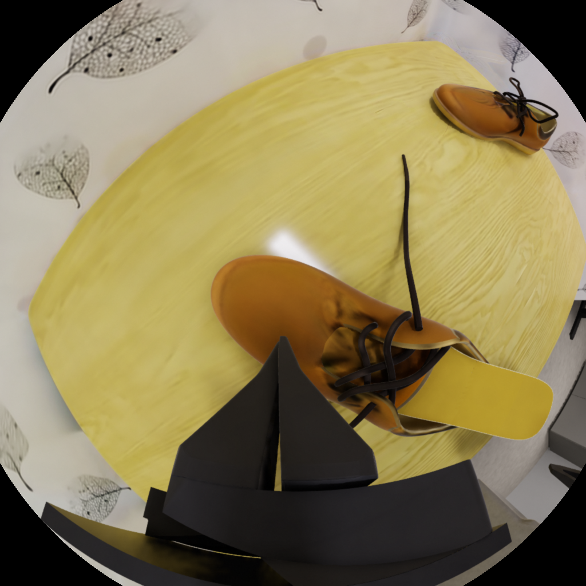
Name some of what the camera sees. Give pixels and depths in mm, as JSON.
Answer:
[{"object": "brown shoe", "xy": [486, 121], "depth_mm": 176}]

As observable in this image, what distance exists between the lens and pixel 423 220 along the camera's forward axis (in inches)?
8.32

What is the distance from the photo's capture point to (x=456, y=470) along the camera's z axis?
1.27 inches

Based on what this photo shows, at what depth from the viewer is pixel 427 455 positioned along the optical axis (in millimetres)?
207

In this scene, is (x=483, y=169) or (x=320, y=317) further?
(x=483, y=169)

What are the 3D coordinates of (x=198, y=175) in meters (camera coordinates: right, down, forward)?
(-0.099, -0.124, 0.210)

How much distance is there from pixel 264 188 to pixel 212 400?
21.5 centimetres

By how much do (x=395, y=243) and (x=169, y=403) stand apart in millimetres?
286

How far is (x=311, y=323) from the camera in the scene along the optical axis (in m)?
0.152

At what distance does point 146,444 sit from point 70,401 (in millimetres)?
148

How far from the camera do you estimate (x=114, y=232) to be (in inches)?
8.21

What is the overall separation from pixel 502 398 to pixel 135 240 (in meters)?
0.367

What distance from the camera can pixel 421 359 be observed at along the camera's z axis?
0.125 metres

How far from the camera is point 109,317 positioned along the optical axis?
0.207 meters

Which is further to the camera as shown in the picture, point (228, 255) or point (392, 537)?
point (228, 255)

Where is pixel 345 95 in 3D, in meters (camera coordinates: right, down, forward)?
(0.066, -0.248, 0.213)

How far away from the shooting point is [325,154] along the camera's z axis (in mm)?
212

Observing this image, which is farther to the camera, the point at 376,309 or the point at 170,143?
the point at 170,143
